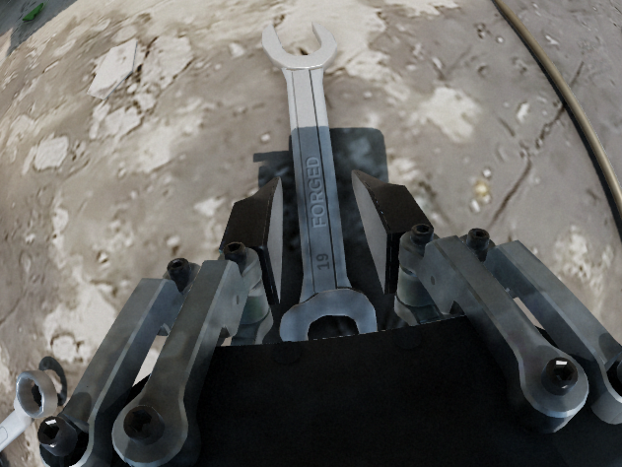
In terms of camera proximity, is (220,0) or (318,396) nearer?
(318,396)

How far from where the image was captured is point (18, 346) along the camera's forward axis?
13.3 centimetres

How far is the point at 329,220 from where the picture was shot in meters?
0.13

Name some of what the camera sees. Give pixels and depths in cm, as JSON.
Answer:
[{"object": "green handled screwdriver", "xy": [545, 57], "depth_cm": 13.8}, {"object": "silver open end wrench", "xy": [311, 172], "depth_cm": 13.3}, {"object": "silver ring wrench", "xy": [25, 417], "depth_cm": 10.9}]

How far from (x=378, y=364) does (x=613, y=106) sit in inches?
9.06

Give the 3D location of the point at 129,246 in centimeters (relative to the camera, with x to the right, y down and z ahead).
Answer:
(-8.6, 0.7, 14.0)

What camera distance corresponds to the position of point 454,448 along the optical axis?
0.03 m

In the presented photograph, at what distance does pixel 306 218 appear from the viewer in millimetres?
130

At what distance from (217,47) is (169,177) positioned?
0.08 metres

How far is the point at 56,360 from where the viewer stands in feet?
0.43

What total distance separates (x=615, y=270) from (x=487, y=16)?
16.7 cm

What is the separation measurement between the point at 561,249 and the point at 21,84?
386 millimetres

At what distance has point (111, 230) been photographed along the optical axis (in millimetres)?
143

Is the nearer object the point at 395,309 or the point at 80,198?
the point at 395,309

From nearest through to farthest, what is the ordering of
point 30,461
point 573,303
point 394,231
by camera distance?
point 573,303
point 394,231
point 30,461

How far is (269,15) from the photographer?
0.537 feet

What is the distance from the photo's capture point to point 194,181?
0.14 m

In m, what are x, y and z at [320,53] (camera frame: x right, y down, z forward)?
(0.005, -0.088, 0.145)
